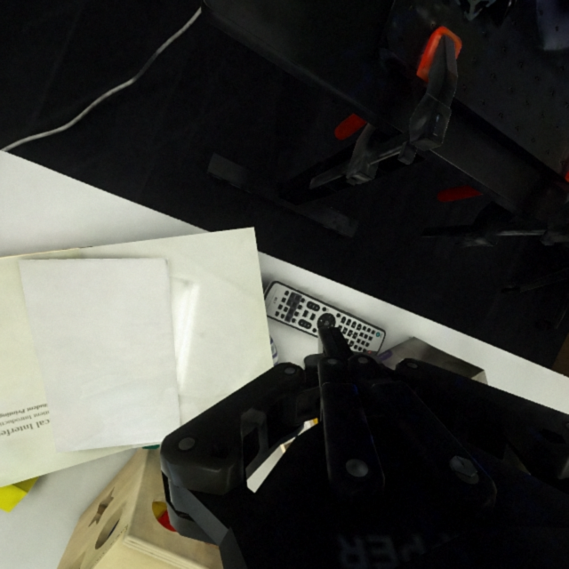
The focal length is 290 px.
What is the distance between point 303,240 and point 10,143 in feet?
3.29

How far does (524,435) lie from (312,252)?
1151 millimetres

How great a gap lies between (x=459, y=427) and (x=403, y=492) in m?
0.05

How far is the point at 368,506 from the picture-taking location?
0.201 feet

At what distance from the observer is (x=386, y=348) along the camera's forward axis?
48.0 cm

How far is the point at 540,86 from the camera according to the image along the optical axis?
0.943ft

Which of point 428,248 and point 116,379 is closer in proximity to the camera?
point 116,379

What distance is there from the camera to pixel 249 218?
44.14 inches

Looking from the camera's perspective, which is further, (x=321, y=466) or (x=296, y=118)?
(x=296, y=118)

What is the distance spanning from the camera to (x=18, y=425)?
306mm

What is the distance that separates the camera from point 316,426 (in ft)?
0.30

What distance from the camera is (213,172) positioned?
98.1 cm

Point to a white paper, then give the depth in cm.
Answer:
[84,342], 30.6 cm

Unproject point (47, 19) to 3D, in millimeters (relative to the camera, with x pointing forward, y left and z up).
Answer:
(862, 709, 794)

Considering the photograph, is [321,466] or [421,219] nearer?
[321,466]

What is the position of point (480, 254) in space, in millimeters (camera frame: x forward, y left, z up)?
(1483, -1009, 153)

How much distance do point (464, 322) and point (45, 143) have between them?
6.304 feet

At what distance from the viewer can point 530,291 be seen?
1629mm
